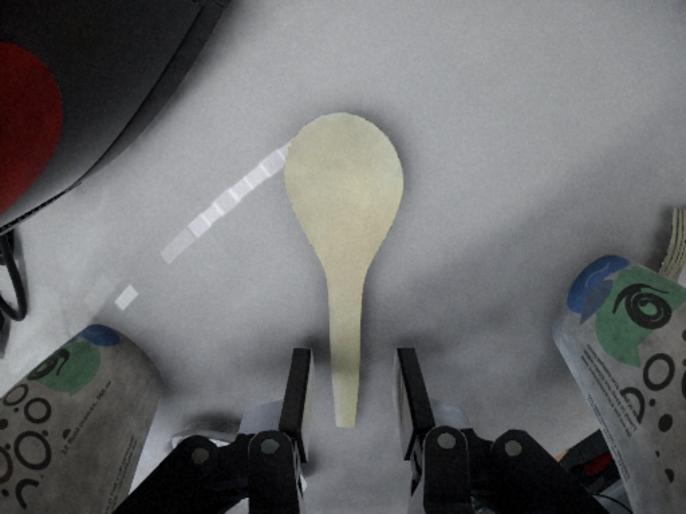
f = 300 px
> Depth estimate for the cream utensil at (338, 201), please.
A) 15.2 cm B) 24.7 cm C) 9.4 cm
C)
> Let me know the depth of pixel (141, 352).
A) 12.1 cm B) 5.7 cm
A)
> Tell me the distance from the viewpoint to pixel (300, 172).
A) 16.4 cm B) 31.3 cm C) 8.6 cm D) 59.9 cm
C)
> I'd like the distance from the camera to the black coffee grinder at (162, 89).
A) 6.7 cm B) 13.7 cm
A)
> From pixel (637, 312), how far is the black coffee grinder at (162, 89)?
A) 11.6 cm B) 17.3 cm C) 25.8 cm
B)
